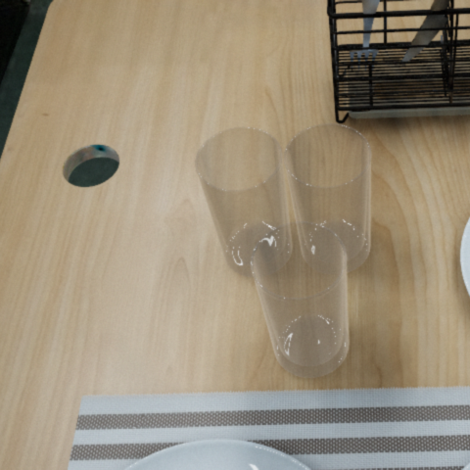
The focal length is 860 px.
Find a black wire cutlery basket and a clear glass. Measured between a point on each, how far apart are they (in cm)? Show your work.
Black wire cutlery basket: at (422, 70), depth ≈ 79.4 cm
Clear glass: at (250, 172), depth ≈ 65.6 cm
Gap in the image plane ≈ 18.0 cm
Depth gap = 79.4 − 65.6 = 13.8 cm
Total distance = √(gap in the image plane² + depth gap²) = √(18.0² + 13.8²) = 22.7 cm
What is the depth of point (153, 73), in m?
0.827
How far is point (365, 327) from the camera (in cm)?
64.2
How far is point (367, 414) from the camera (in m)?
0.597
